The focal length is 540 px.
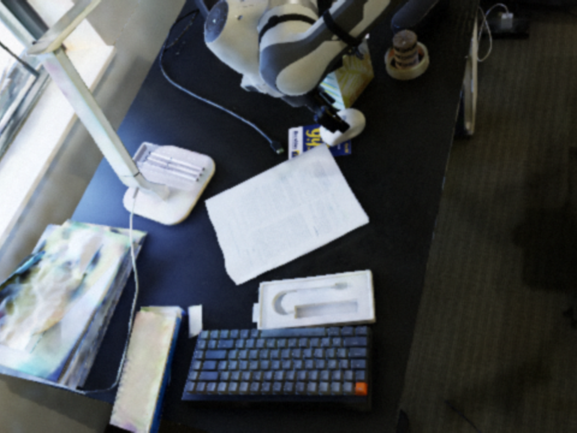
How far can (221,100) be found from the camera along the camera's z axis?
4.229 feet

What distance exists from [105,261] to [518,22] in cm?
178.3

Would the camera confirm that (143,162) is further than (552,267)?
No

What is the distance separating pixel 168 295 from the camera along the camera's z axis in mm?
1063

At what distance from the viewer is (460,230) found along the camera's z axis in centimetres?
172.7

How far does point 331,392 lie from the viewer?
2.712 ft

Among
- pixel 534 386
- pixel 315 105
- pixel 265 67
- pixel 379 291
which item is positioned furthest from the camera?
pixel 534 386

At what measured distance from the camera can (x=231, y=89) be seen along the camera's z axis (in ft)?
4.26

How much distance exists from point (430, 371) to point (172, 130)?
97.9cm

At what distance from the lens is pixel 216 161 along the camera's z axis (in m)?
1.20

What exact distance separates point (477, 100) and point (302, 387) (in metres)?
1.48

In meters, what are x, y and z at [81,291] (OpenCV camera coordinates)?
(-0.399, 0.145, 1.068)

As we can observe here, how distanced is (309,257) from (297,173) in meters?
0.20

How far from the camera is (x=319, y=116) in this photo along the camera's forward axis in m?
0.99

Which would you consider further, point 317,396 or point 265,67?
point 317,396

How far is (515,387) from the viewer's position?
145.3cm

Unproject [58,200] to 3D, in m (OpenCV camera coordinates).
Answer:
(-0.567, -0.040, 1.369)
